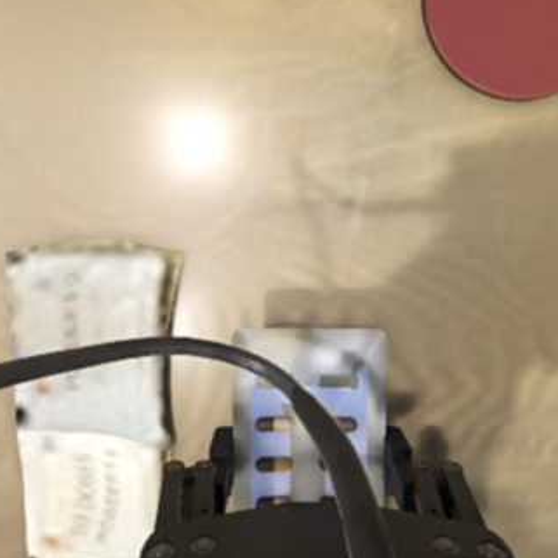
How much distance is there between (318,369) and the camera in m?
0.170

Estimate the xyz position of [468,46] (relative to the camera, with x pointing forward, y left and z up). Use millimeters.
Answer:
(182, -82, 101)

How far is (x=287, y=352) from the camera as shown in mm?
169

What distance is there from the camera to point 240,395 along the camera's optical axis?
0.561 ft

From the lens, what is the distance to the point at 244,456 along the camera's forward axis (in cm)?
17.5

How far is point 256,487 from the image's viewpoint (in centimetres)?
17.7

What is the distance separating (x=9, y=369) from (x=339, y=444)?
44mm

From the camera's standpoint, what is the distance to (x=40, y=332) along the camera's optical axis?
202mm

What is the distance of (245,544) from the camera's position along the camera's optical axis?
112 mm

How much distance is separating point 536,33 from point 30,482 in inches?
11.97

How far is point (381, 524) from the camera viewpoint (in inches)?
2.01

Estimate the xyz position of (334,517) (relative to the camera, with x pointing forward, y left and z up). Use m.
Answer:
(0.121, -0.016, -0.064)

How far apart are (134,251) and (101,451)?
0.094 meters

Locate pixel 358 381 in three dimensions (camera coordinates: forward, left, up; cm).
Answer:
(17.0, -3.2, -3.8)

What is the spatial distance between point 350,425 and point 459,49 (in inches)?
6.39

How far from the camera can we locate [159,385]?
0.202 meters

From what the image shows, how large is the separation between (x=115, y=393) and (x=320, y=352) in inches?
3.92
